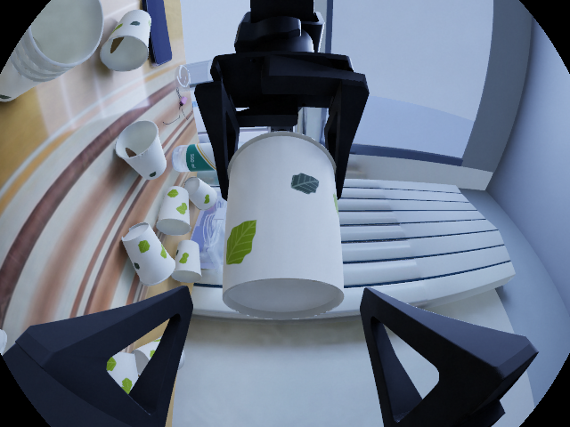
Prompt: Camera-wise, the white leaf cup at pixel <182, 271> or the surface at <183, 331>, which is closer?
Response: The surface at <183, 331>.

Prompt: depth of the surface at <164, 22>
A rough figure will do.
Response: Approximately 27 cm.

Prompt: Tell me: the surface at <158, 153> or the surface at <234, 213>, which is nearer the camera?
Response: The surface at <234, 213>.

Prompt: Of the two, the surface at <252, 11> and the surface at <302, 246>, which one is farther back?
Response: The surface at <252, 11>.

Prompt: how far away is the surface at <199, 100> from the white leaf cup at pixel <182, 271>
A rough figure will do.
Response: Approximately 45 cm.

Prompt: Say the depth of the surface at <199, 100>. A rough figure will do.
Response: Approximately 12 cm.

